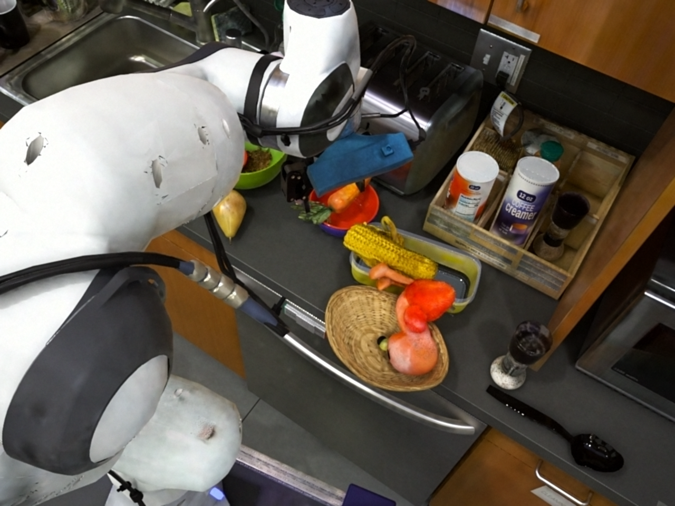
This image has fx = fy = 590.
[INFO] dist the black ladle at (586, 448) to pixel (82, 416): 91 cm
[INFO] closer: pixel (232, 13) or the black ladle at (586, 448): the black ladle at (586, 448)
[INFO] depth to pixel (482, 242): 115 cm
